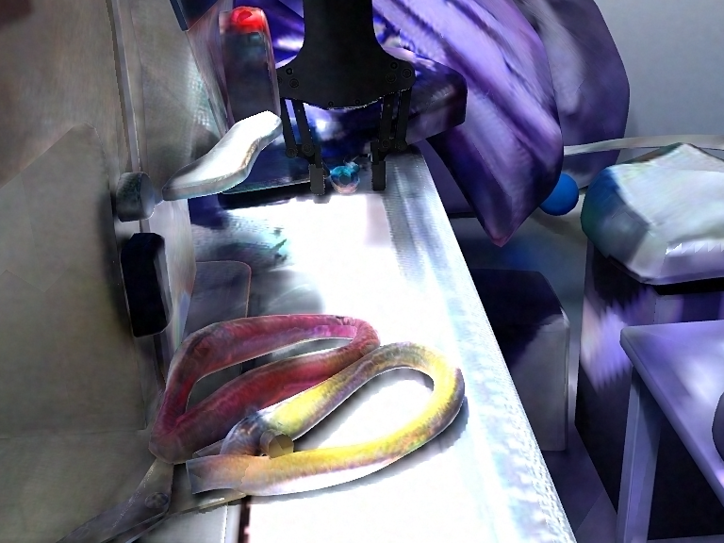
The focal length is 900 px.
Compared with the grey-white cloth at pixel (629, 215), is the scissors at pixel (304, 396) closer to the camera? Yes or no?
yes
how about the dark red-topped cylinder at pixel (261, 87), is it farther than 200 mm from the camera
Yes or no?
yes
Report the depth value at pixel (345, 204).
568 mm
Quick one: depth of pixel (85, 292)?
330 mm
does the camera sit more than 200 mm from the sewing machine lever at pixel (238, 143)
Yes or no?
yes
